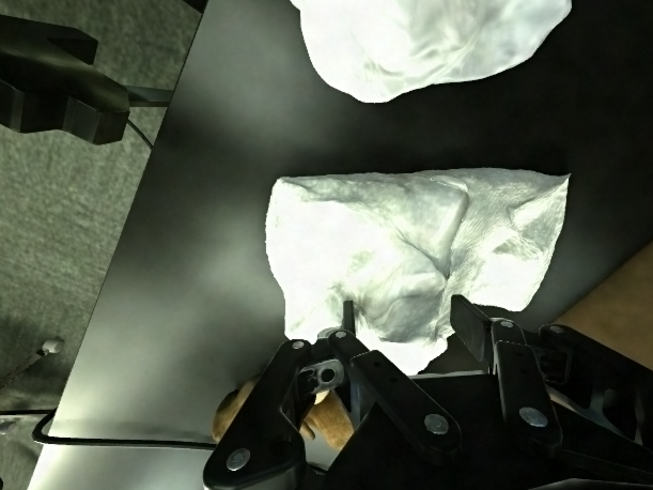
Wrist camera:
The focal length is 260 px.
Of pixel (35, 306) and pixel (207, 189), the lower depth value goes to pixel (207, 189).
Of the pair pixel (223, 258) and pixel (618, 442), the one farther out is pixel (223, 258).
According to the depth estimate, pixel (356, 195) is 163 millimeters from the camera.
